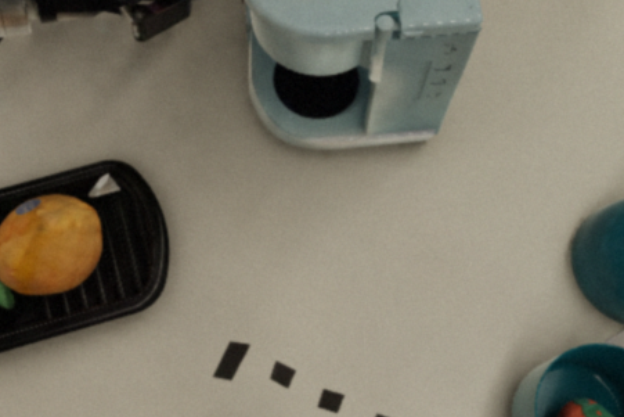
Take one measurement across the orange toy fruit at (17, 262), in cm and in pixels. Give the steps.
True size: about 6.9 cm
Endpoints: (4, 219), (27, 294)
Size in pixels = sqrt((27 - 4)^2 + (294 - 219)^2) = 78 px
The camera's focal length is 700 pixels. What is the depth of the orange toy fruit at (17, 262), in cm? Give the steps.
Distance from the camera = focal length * true size / size in pixels = 700 * 6.9 / 78 = 61.9 cm
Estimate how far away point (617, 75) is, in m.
0.732
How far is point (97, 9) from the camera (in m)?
0.604
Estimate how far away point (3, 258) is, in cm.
59.1
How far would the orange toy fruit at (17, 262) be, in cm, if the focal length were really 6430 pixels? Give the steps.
Distance from the camera = focal length * true size / size in pixels = 6430 * 6.9 / 78 = 568.8 cm
